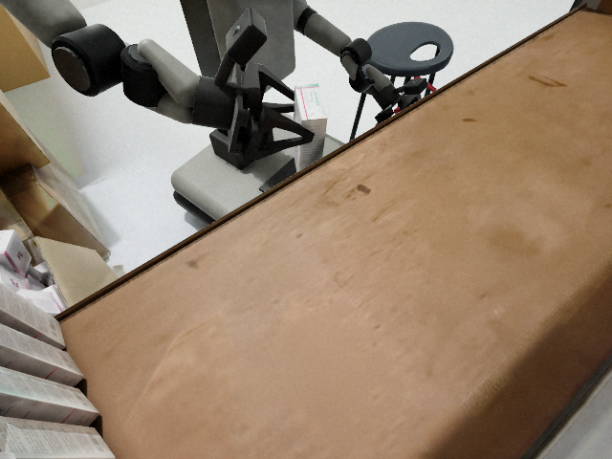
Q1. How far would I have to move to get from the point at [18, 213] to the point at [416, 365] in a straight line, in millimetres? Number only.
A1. 997

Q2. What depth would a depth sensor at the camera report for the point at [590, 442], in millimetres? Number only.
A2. 250

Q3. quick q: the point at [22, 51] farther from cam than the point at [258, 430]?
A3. Yes.

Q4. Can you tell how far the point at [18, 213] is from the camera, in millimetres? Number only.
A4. 879

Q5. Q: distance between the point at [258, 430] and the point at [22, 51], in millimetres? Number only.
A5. 2140

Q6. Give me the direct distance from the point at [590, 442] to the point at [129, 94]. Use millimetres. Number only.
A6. 526

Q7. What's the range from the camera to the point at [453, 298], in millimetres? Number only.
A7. 331

